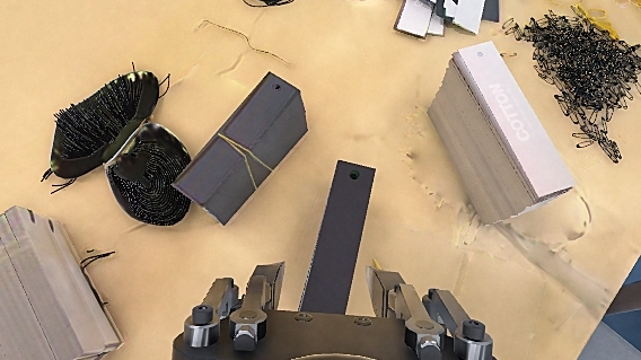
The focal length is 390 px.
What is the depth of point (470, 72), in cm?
30.2
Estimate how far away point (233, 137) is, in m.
0.318
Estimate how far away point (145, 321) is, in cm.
33.6
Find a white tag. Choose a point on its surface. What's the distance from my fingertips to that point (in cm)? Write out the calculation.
Where the fingertips would meet: pixel (325, 269), depth ≈ 22.5 cm
White tag: pixel (492, 76), depth ≈ 30.0 cm
Ahead = object depth - fingertip depth = 30.0 - 22.5 = 7.5 cm
Right of the fingertips ≈ 13.3 cm
Down from the fingertips ≈ -12.6 cm
Straight-line distance = sqrt(ahead^2 + right^2 + down^2) = sqrt(7.5^2 + 13.3^2 + (-12.6)^2) = 19.8 cm
